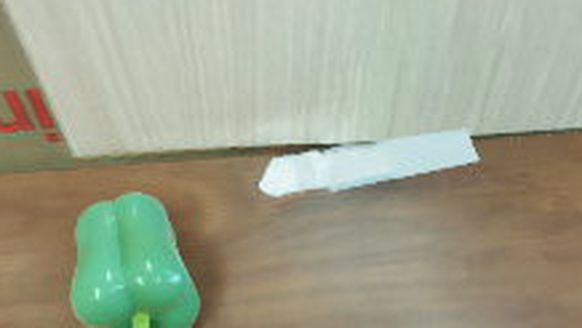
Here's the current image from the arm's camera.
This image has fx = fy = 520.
(1) Range to the green bell pepper located at 129,310?
A) 53 centimetres
B) 18 centimetres
C) 26 centimetres
D) 37 centimetres
Solution: B
(2) Range to the spot at 575,289?
A) 71 centimetres
B) 21 centimetres
C) 12 centimetres
D) 39 centimetres
Solution: B
(3) Range to the spot at 372,124?
A) 83 centimetres
B) 26 centimetres
C) 47 centimetres
Solution: B
(4) Range to the spot at 278,302?
A) 21 centimetres
B) 144 centimetres
C) 76 centimetres
D) 40 centimetres
Solution: A
(5) Range to the spot at 86,222?
A) 20 centimetres
B) 40 centimetres
Solution: A
